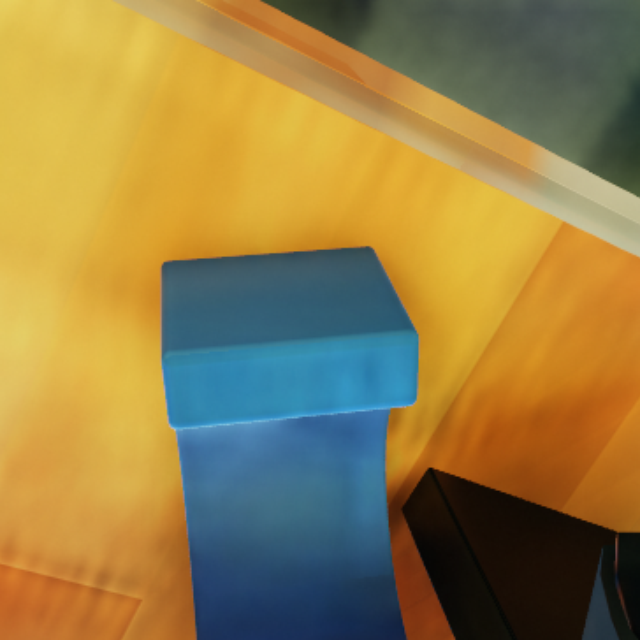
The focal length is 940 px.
Prompt: Along the approach axis only, how far from the fingertips to the blue block? A rough figure will do.
Response: Approx. 5 cm.

Prompt: gripper axis vs the blue block: inside 1 cm?
Response: No.

Prompt: For alignment with the surface at (37, 247), is a rightward move of the end effector required?
Response: No.

Prompt: Give me the fingertip distance to the surface at (315, 486). A rough figure will do.
Response: Around 5 cm to the surface at (315, 486).

